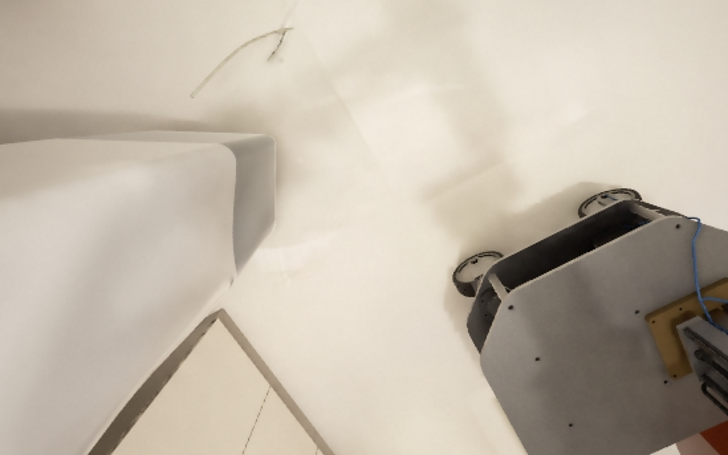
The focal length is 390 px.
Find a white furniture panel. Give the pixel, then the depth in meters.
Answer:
(287, 453), 1.195 meters

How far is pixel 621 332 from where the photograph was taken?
2.559ft

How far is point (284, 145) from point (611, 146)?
944 millimetres

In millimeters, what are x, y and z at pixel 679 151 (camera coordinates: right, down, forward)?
(935, -224, 1038)

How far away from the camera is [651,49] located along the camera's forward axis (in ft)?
3.146

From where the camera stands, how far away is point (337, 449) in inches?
56.28

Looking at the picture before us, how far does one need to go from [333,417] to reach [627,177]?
122.3cm

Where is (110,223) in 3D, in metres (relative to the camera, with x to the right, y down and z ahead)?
(-0.262, -0.007, 0.442)

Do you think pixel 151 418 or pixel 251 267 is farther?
pixel 251 267

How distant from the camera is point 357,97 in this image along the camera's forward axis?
3.458 feet

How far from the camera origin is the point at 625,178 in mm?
1073

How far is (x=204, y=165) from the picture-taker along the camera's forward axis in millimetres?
644

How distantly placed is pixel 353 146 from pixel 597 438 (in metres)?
0.931

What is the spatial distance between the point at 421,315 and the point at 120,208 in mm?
963

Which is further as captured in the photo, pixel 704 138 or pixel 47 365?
pixel 704 138

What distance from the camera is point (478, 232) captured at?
45.43 inches

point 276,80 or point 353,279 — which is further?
point 353,279

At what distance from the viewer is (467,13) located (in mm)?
967
